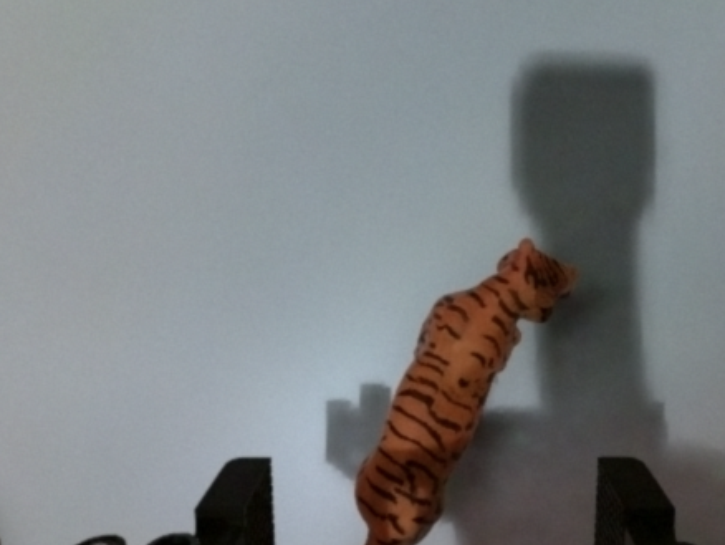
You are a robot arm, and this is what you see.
Tell me whether the orange tiger toy at (475,328) is closer to the camera than the spot at (643,144). True or false?
Answer:
true
What distance separates the spot at (419,28) from the camera? Reply in plain English.
Answer:
Approximately 239 millimeters.
Range to the spot at (42,252)? Reply in plain English.
Answer:
Roughly 245 millimeters from the viewpoint.
which of the spot at (338,484) and the spot at (373,458) does the camera see from farther away
Reply in plain English.
Answer:
The spot at (338,484), I'd say.
